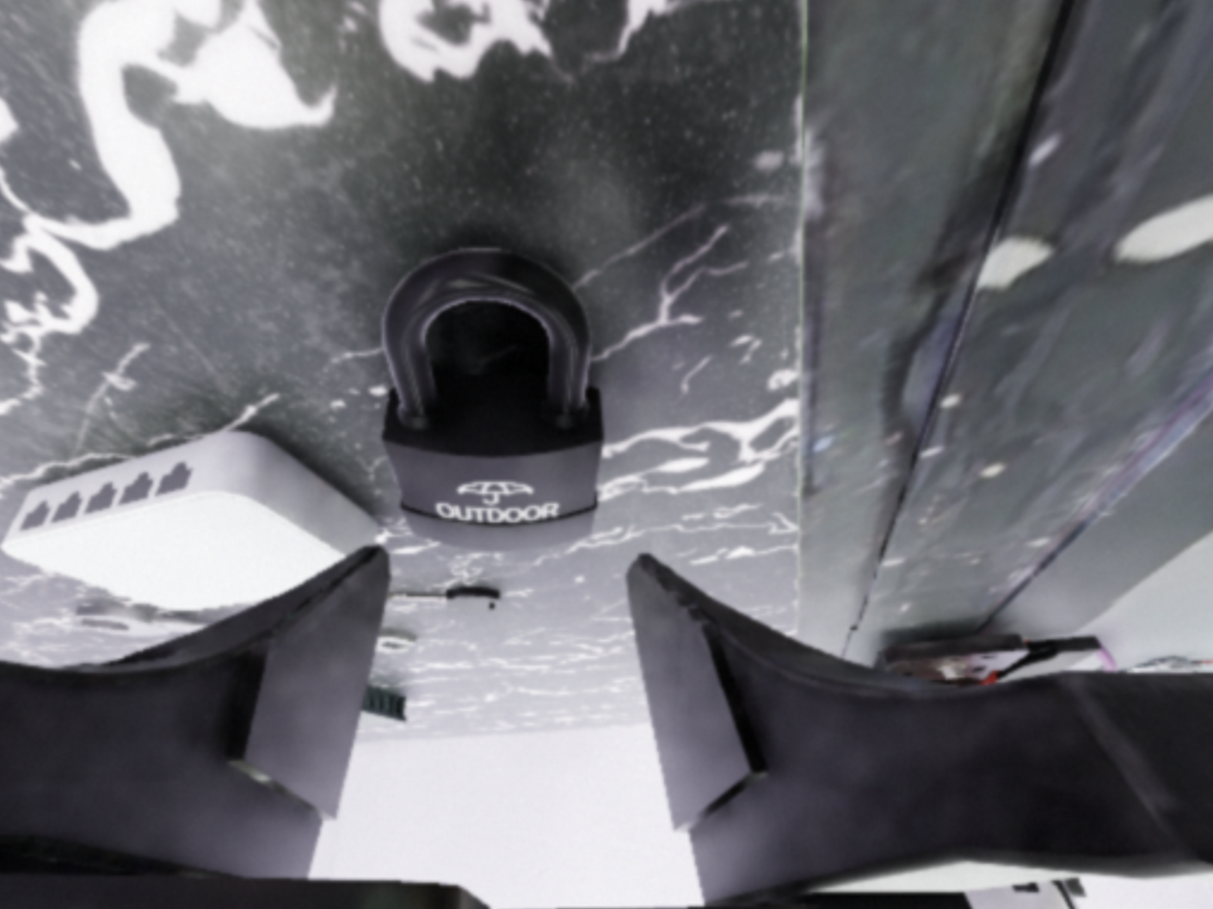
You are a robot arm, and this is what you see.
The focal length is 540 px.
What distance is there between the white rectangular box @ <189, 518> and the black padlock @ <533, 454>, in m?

Approximately 0.106 m.

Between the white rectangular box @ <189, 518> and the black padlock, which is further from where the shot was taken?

That would be the white rectangular box.

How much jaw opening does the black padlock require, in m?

Close to 0.052 m.

